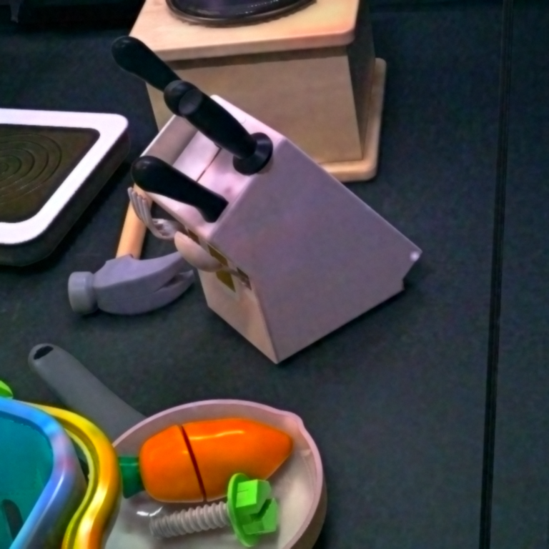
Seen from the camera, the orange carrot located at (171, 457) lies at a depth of 55.4 cm.
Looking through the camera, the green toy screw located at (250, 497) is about 53.5 cm away.
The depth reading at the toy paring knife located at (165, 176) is 54.9 cm.
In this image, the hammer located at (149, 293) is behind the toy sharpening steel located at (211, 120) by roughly 14.9 cm.
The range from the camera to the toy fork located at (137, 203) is 62.6 cm.
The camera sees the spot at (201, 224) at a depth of 58.4 cm.
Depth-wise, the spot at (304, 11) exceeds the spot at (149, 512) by 16.4 cm.
